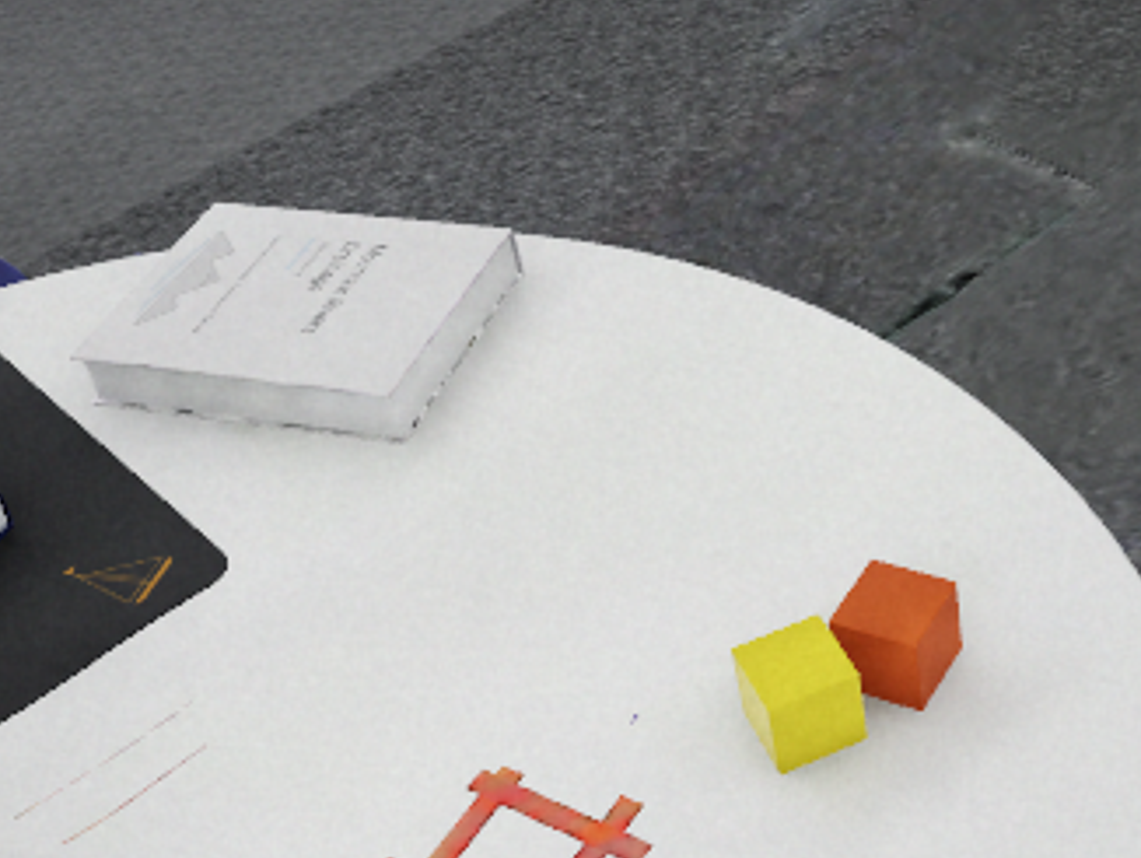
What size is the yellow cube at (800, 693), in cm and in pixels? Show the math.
Physical span ≈ 6.8 cm
Edges: (775, 630), (825, 755)
Apparent span = sqrt((825 - 775)^2 + (755 - 630)^2) = 135 px
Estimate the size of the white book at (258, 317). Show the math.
Physical span ≈ 24.5 cm
Edges: (115, 305), (479, 338)
Apparent span = sqrt((479 - 115)^2 + (338 - 305)^2) = 365 px
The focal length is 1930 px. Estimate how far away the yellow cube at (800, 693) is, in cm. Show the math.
Depth = focal length * physical span / apparent span = 1930 * 6.8 / 135 = 97.2 cm
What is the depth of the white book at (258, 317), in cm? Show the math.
Depth = focal length * physical span / apparent span = 1930 * 24.5 / 365 = 129.5 cm
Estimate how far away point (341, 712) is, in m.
1.042
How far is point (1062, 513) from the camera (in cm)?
109.2
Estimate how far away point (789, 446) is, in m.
1.161
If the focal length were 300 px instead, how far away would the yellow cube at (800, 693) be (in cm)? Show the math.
Depth = focal length * physical span / apparent span = 300 * 6.8 / 135 = 15.1 cm
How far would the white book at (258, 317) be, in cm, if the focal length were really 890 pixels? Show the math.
Depth = focal length * physical span / apparent span = 890 * 24.5 / 365 = 59.7 cm
